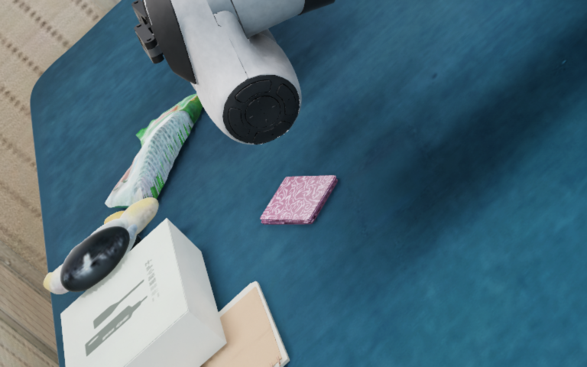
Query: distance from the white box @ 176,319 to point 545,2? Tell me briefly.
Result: Roughly 0.48 meters in a straight line.
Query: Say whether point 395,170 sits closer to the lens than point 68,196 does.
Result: yes
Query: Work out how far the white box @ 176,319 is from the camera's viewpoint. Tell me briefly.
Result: Close to 1.55 meters.
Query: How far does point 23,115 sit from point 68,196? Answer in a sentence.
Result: They're about 0.50 meters apart.
